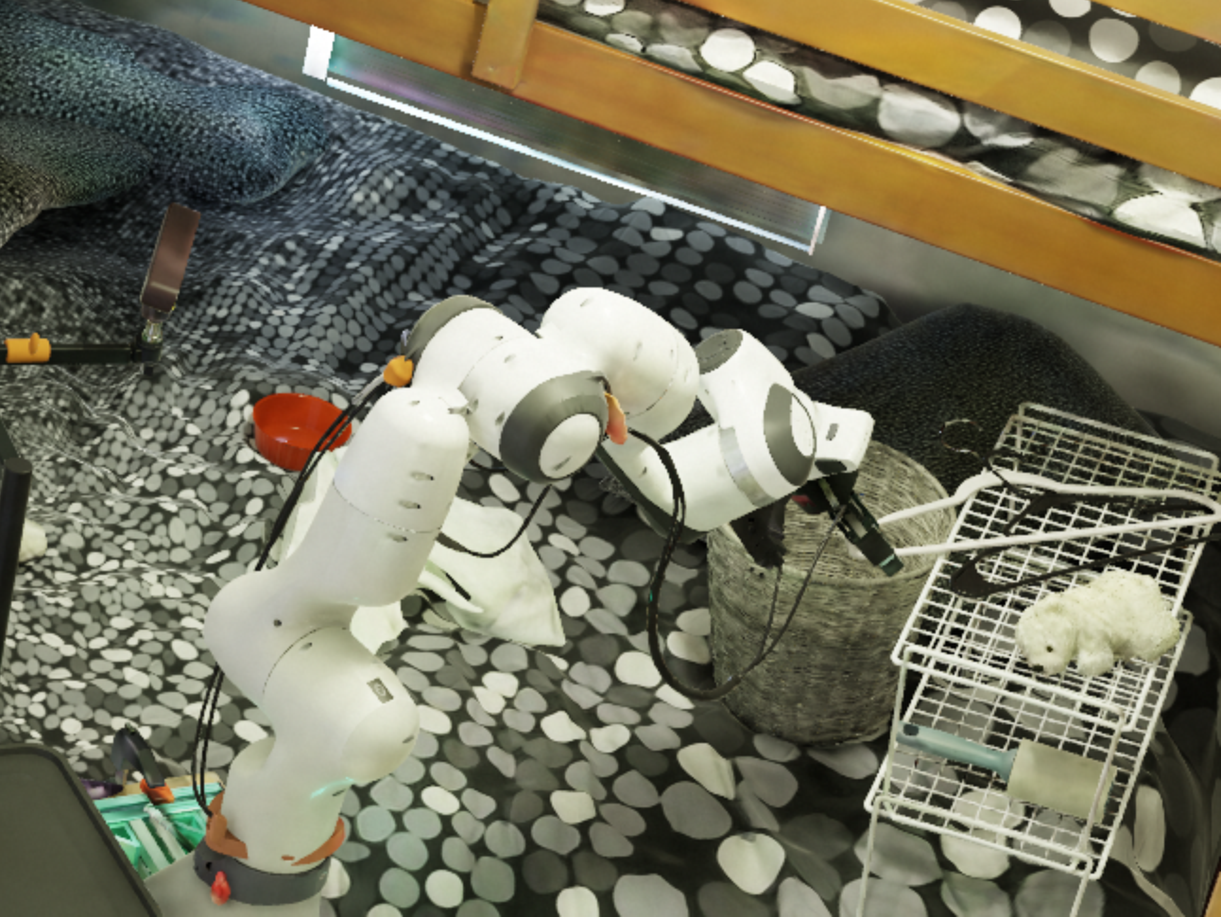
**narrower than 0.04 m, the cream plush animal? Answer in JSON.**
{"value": false}

